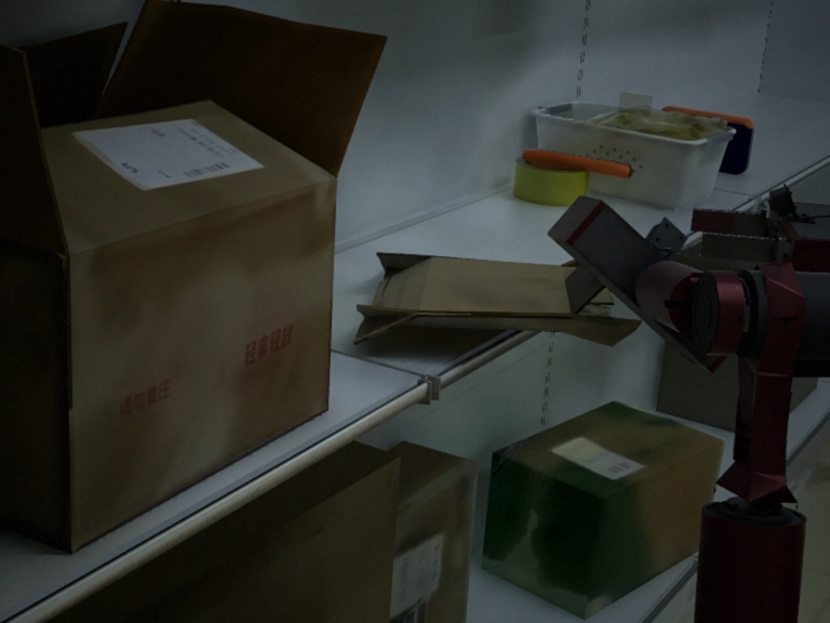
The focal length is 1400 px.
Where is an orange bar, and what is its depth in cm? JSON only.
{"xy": [543, 158], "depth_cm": 183.7}
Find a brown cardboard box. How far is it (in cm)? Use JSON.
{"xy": [447, 282], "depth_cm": 130.9}
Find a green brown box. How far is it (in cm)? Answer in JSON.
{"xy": [593, 509], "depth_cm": 188.6}
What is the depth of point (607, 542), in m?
1.919
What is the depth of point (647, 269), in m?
1.058
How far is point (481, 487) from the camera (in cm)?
206.8
